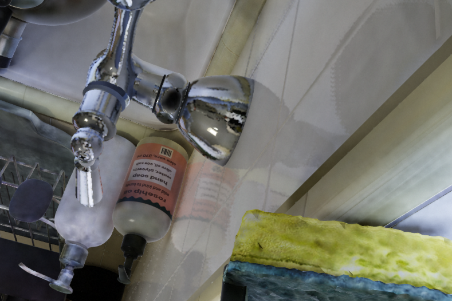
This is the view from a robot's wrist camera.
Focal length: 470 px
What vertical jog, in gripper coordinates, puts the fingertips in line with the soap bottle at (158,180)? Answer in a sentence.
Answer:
For the arm to point straight at the soap bottle at (158,180), its up/down shift in the tool frame is 0.053 m down.
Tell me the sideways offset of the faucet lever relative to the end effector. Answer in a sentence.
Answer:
Taken left-right from the claw, the faucet lever is located 0.130 m to the left.
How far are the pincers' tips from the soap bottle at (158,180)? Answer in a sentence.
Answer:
The distance from the fingertips to the soap bottle at (158,180) is 0.423 m.
